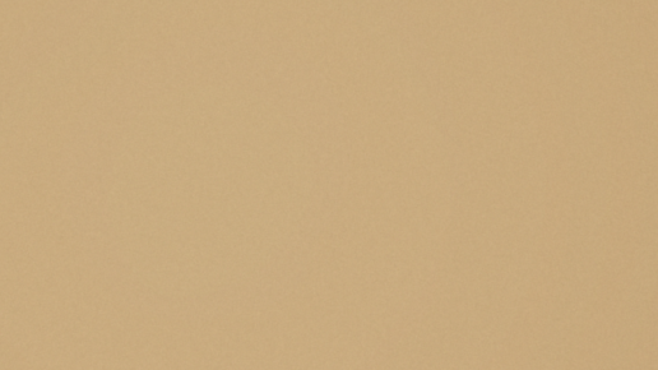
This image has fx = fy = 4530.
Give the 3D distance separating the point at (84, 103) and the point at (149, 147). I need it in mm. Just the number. 10
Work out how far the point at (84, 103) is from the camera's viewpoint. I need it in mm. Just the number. 439
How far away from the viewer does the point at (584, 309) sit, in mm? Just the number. 479
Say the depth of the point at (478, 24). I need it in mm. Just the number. 449
